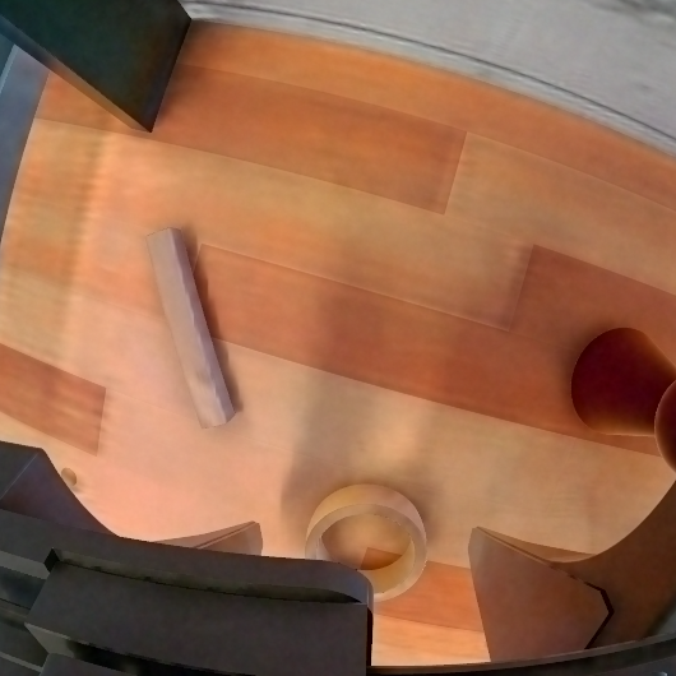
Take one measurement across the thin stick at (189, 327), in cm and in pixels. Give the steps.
Actual span ≈ 1.2 cm
Edge pixels: (170, 333), (206, 322)
Span in the image = √((206 − 170)² + (333 − 322)²) = 38 px
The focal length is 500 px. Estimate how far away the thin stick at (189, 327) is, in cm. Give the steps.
Depth = focal length × actual span / span in the image = 500 × 1.2 / 38 = 15.8 cm
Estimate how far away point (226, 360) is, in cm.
16.5
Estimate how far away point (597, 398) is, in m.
0.148
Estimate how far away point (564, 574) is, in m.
0.078
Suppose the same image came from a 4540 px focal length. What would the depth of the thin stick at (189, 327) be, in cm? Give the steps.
Depth = focal length × actual span / span in the image = 4540 × 1.2 / 38 = 143.4 cm
